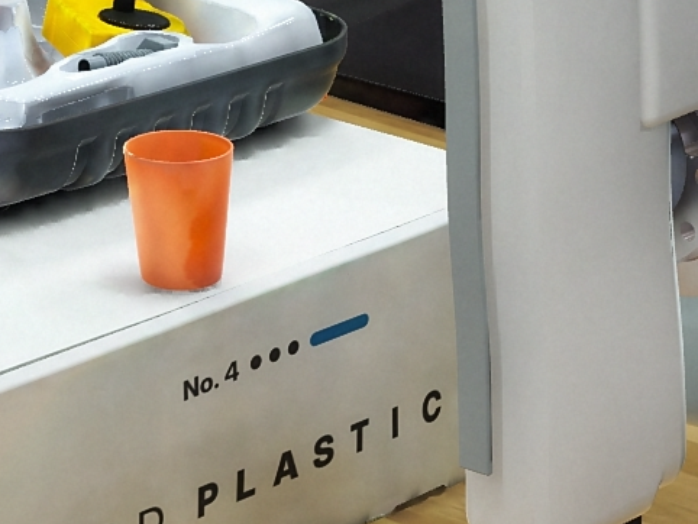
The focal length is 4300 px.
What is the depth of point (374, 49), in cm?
223.9
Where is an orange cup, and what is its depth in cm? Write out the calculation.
Pixel: (175, 223)
Endpoints: (178, 130), (178, 290)
Apparent span = 290 − 130 = 160 px
Actual span ≈ 6.2 cm
Depth = focal length × actual span / apparent span = 4300 × 6.2 / 160 = 166.6 cm
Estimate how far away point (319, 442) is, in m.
1.63
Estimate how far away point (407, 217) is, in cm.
166.4
